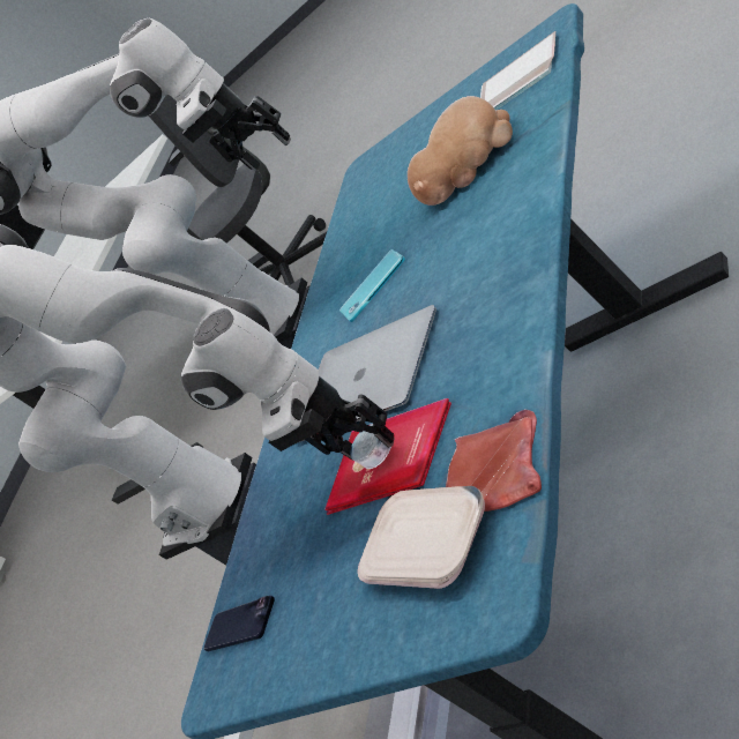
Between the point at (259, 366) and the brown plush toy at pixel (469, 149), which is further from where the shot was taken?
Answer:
brown plush toy at pixel (469, 149)
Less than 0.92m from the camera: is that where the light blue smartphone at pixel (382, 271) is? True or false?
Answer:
false
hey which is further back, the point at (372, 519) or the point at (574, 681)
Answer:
point at (574, 681)
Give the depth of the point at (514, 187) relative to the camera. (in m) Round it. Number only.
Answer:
1.8
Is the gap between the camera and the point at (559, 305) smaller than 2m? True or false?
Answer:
true
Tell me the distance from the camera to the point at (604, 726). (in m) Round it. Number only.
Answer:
1.9
